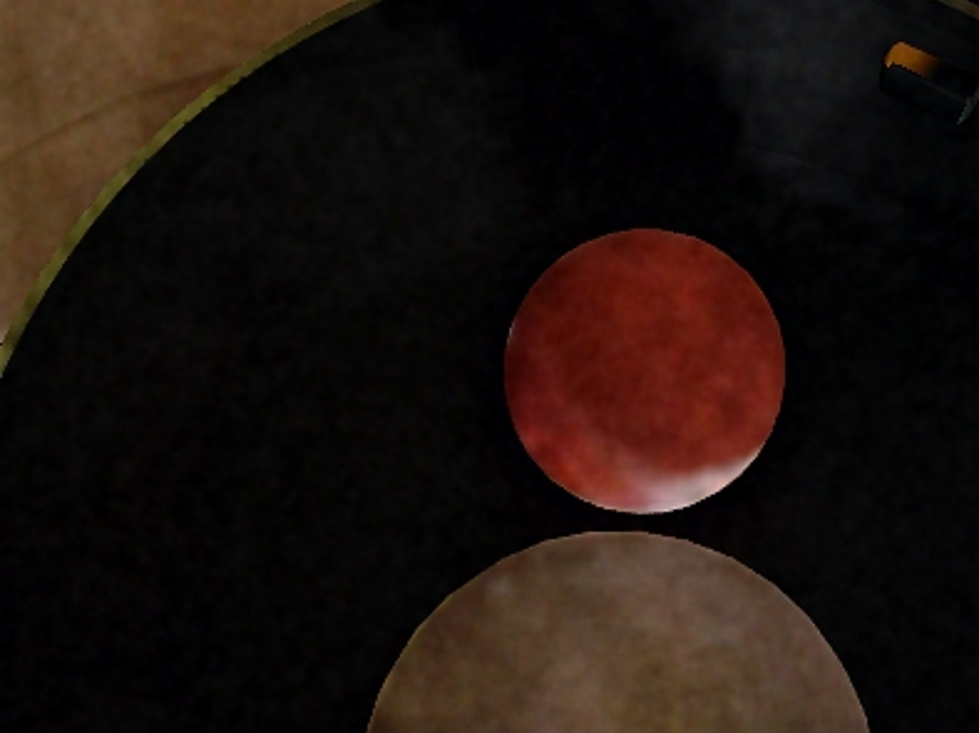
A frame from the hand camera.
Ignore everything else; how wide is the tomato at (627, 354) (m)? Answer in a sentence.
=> The width of the tomato at (627, 354) is 0.046 meters.
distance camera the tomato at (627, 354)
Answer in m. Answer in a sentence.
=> The scene depth at the tomato at (627, 354) is 0.148 meters.
